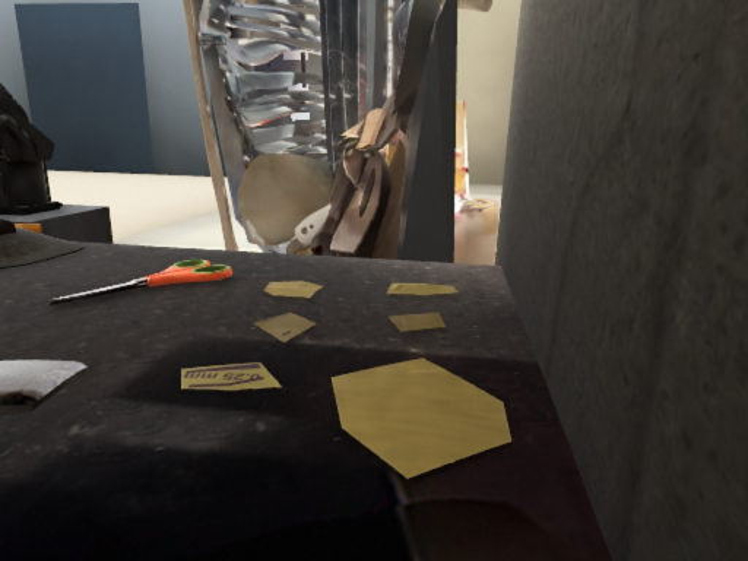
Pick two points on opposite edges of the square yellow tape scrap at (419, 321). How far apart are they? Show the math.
Actual size: about 2.8 cm
Edge pixels: (394, 324), (442, 319)
Apparent size = sqrt((442 - 394)^2 + (324 - 319)^2) = 48 px
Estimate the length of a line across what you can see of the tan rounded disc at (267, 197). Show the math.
Actual size: about 14.2 cm
Edge pixels: (236, 193), (324, 206)
Apparent size = sqrt((324 - 236)^2 + (206 - 193)^2) = 89 px
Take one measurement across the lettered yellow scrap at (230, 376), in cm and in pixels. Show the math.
Actual size: about 3.6 cm
Edge pixels: (181, 380), (271, 374)
Apparent size = sqrt((271 - 181)^2 + (380 - 374)^2) = 90 px
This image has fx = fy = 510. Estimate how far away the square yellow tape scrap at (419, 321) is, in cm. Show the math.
Distance from the camera = focal length * actual size / apparent size = 510 * 2.8 / 48 = 29.8 cm
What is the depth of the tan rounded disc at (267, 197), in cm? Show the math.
Distance from the camera = focal length * actual size / apparent size = 510 * 14.2 / 89 = 81.4 cm
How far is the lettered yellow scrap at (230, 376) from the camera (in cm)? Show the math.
Distance from the camera = focal length * actual size / apparent size = 510 * 3.6 / 90 = 20.4 cm
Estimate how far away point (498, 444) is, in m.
0.171
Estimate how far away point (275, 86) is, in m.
0.811
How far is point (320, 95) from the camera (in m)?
0.886
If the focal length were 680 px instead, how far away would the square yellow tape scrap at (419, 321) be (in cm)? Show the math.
Distance from the camera = focal length * actual size / apparent size = 680 * 2.8 / 48 = 39.7 cm
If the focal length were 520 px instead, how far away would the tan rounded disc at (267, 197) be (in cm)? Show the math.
Distance from the camera = focal length * actual size / apparent size = 520 * 14.2 / 89 = 83.0 cm
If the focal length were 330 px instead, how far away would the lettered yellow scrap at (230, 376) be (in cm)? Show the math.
Distance from the camera = focal length * actual size / apparent size = 330 * 3.6 / 90 = 13.2 cm
